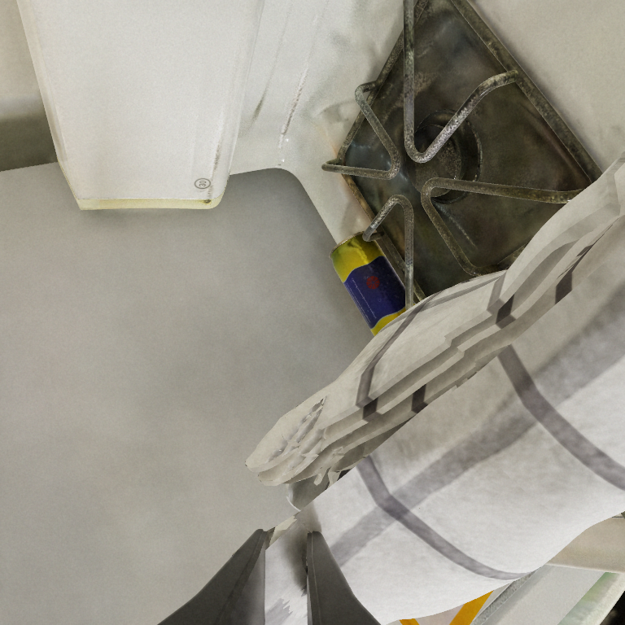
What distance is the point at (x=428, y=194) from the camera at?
about 14.9 in
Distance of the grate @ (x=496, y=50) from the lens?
about 12.4 in
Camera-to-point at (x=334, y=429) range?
about 4.3 in
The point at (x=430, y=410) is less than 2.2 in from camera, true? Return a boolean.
false
